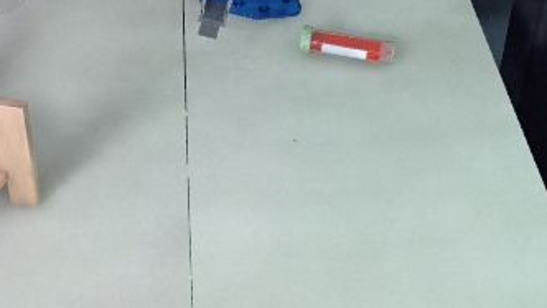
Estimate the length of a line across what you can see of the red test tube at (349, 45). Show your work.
Physical size ≈ 10.5 cm
Opposite edges: (311, 39), (393, 53)
Size in the image = √((393 - 311)² + (53 - 39)²) = 83 px
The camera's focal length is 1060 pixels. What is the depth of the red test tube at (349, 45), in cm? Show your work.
Depth = focal length · physical size / size in the image = 1060 · 10.5 / 83 = 134.1 cm
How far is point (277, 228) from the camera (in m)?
1.11
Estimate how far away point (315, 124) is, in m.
1.24
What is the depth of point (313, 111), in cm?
126.3
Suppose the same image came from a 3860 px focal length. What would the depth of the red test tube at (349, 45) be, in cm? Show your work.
Depth = focal length · physical size / size in the image = 3860 · 10.5 / 83 = 488.3 cm
